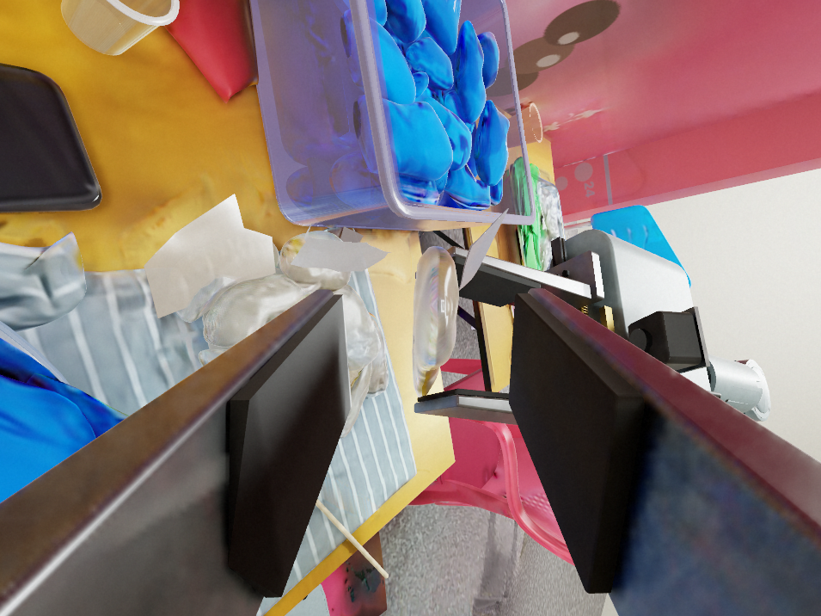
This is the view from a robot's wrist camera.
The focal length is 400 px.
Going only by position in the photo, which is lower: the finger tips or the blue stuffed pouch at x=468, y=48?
In the photo, the finger tips appear lower than the blue stuffed pouch at x=468, y=48.
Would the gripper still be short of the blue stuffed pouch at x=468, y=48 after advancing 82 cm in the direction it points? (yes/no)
no
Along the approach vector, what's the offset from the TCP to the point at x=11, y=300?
Only counting the approach direction, the point at x=11, y=300 is forward of the fingertip plane by 11.7 cm.
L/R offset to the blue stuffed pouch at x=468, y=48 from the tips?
The left/right gap between the gripper fingers and the blue stuffed pouch at x=468, y=48 measures 4.5 cm right.
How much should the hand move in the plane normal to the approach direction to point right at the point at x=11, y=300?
Aligning the claw with the point at x=11, y=300 in gripper coordinates takes 21.5 cm left and 1.5 cm down.
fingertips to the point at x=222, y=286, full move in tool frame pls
Measured from the fingertips in the gripper's own frame, the point at x=222, y=286 lies 14.9 cm left, 2.5 cm down and 19.8 cm forward.
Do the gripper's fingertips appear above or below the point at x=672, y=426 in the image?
In the image, the gripper's fingertips are above the point at x=672, y=426.
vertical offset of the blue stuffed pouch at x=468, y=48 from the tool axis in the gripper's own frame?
The gripper's vertical error to the blue stuffed pouch at x=468, y=48, expressed in its own frame, is 18.6 cm up.
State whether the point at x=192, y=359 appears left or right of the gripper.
With respect to the fingers, the point at x=192, y=359 is located on the left.
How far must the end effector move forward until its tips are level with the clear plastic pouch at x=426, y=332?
For the fingertips to be even with the clear plastic pouch at x=426, y=332, the arm must advance 0.5 cm.
